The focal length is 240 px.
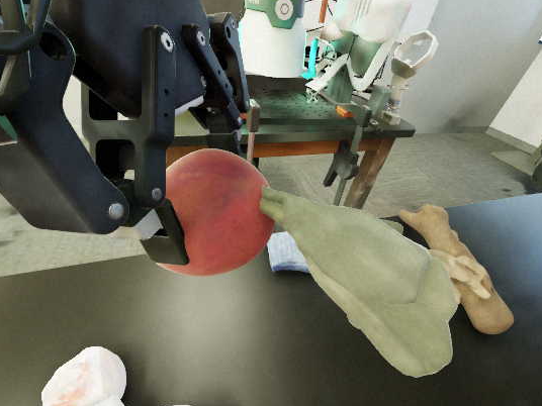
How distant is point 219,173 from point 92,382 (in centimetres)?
22.3

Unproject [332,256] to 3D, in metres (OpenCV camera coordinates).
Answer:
(0.032, 0.027, 0.118)

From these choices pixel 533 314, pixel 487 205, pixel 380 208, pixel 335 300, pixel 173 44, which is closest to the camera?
pixel 173 44

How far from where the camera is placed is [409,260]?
0.117 metres

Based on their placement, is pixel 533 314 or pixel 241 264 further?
pixel 533 314

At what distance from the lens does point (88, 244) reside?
1257mm

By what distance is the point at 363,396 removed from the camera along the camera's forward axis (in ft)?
0.812

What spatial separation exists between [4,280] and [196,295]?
23.1cm

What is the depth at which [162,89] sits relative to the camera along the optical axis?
0.299 ft

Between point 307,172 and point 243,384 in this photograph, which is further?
point 307,172

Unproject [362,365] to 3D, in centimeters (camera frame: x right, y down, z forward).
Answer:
(10.6, 18.5, 26.9)

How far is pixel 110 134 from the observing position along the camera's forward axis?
94mm

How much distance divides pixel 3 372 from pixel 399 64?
0.754 m

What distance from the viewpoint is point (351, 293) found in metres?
0.112

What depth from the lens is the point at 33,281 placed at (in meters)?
0.322

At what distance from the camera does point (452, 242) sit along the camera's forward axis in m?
0.342

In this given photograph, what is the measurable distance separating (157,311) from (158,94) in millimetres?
288
